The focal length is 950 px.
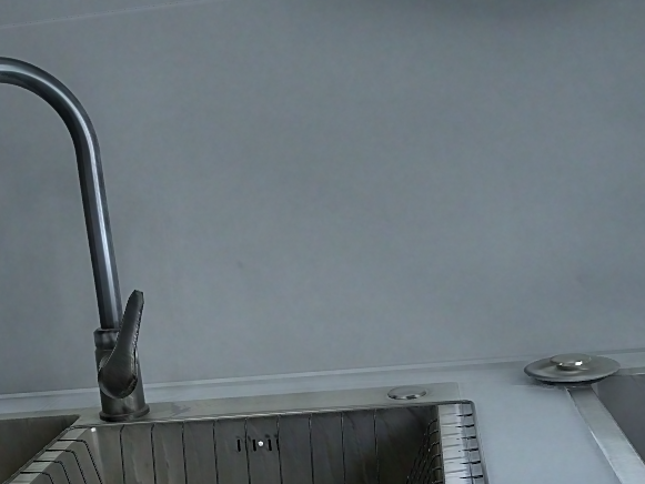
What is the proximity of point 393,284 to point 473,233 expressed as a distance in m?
0.099

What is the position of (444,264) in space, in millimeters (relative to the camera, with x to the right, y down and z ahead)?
(128, 24, 1008)

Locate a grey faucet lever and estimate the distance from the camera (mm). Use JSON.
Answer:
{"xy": [112, 383], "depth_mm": 879}

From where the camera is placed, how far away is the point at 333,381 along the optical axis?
100.2cm

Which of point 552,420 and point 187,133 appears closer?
point 552,420

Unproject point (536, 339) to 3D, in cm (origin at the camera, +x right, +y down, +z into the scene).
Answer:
(22.5, 10.2, 100.9)

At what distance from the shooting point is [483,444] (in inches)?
30.19

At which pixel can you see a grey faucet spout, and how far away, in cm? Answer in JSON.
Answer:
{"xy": [98, 237], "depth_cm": 91.8}

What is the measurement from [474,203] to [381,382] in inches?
8.21

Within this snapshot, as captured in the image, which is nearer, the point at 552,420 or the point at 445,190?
the point at 552,420

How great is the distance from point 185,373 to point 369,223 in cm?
26.3

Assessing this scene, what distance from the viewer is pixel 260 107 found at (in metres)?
1.004

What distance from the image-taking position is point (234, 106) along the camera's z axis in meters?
1.006

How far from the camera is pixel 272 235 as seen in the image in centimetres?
102.0

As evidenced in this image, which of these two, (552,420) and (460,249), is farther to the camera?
(460,249)

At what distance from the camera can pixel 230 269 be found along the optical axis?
102.9cm

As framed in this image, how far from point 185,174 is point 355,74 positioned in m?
0.208

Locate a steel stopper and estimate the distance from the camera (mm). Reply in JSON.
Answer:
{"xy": [546, 372], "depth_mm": 921}

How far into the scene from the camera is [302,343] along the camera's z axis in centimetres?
103.3

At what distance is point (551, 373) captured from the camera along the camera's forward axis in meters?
0.916
